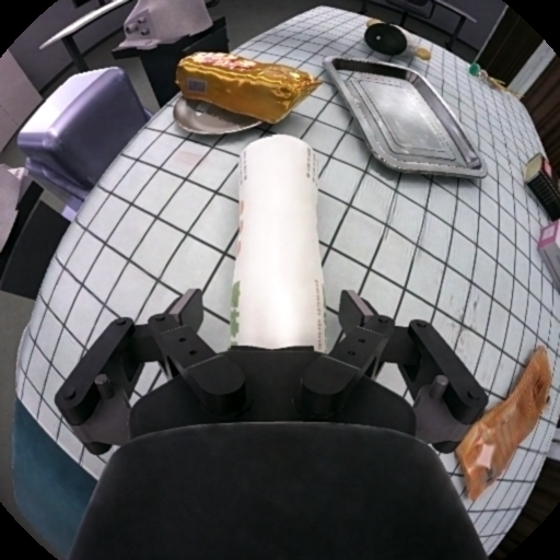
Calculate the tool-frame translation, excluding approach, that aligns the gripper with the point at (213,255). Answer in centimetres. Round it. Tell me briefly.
You'd move 5 cm to the left and 2 cm up.

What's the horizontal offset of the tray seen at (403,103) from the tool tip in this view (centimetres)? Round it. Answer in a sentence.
Lining my fingers up with the tray seen at (403,103) takes a sideways move of 18 cm to the right.

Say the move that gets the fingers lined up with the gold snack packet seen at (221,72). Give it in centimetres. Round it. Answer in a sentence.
For the TCP to aim directly at the gold snack packet seen at (221,72), the required in-plane correction is 5 cm to the left and 20 cm up.

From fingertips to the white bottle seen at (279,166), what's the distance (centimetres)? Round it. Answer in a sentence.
The distance from the fingertips to the white bottle seen at (279,166) is 9 cm.

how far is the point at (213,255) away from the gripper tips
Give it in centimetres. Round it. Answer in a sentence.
The Euclidean distance from the gripper fingertips to the point at (213,255) is 7 cm.

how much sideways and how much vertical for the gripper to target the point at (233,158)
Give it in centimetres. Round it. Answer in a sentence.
To line the gripper up with the point at (233,158), it should move 4 cm to the left and 10 cm up.

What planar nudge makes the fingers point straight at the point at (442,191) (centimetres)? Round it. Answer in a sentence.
The alignment correction needed for the point at (442,191) in the gripper frame is 19 cm to the right and 8 cm up.

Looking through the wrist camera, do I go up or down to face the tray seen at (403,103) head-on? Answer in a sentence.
As shown by the wrist cam, the gripper reaches the tray seen at (403,103) in aim by moving up.

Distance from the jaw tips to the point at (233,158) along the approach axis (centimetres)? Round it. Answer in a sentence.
To be level with the point at (233,158), the gripper must still advance 10 cm.

